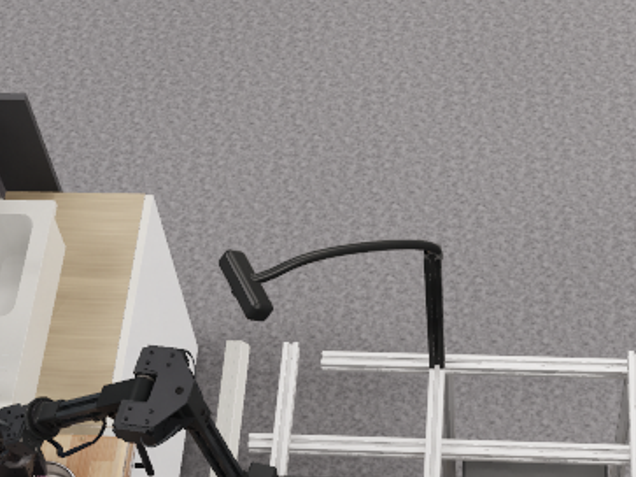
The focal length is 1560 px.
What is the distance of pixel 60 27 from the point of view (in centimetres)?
324.7

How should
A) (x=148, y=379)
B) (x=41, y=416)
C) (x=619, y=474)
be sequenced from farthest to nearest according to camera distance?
(x=619, y=474) > (x=41, y=416) > (x=148, y=379)

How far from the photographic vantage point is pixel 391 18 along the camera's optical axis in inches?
125.35

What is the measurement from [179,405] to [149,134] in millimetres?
1545

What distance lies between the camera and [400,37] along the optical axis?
3152 mm

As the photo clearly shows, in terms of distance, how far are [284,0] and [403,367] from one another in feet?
4.479

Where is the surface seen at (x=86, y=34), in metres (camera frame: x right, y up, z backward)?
(-0.474, 0.418, -3.229)

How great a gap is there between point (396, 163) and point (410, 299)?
0.305m

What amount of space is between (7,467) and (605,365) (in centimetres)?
77.0

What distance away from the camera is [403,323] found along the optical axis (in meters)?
2.770

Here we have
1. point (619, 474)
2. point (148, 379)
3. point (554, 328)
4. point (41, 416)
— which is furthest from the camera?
point (554, 328)

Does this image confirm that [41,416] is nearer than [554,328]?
Yes

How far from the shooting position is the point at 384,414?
267.0 centimetres

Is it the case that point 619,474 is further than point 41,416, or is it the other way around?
point 619,474

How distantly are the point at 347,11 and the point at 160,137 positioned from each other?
478 millimetres

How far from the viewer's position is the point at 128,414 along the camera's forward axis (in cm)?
158.6

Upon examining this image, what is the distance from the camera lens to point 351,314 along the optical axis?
279.0cm

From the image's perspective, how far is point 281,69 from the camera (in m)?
3.131

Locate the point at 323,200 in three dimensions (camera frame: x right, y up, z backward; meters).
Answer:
(0.010, 0.071, -2.938)

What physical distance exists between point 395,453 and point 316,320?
82.1 cm

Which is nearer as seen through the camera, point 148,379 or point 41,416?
point 148,379

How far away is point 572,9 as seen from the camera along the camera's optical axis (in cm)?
315.6

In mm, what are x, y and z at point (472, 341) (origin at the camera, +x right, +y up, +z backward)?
(271, -180, -2737)
